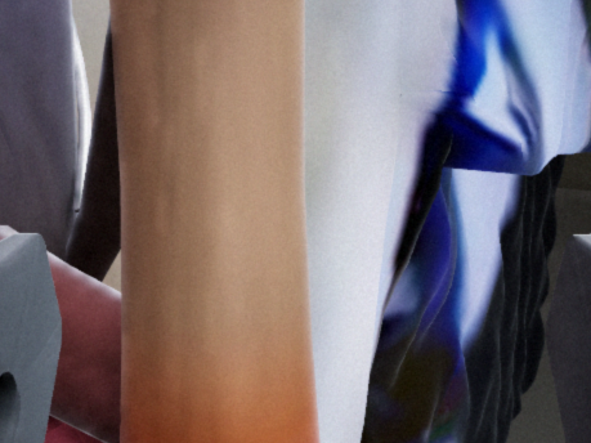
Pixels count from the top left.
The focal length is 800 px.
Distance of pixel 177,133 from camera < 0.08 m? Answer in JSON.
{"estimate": false}
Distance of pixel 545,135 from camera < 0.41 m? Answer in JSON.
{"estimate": false}
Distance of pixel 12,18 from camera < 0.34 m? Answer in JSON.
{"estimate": true}
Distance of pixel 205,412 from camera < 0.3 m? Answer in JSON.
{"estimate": true}
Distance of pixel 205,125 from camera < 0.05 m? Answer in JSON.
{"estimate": false}
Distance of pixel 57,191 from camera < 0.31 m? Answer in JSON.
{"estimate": true}
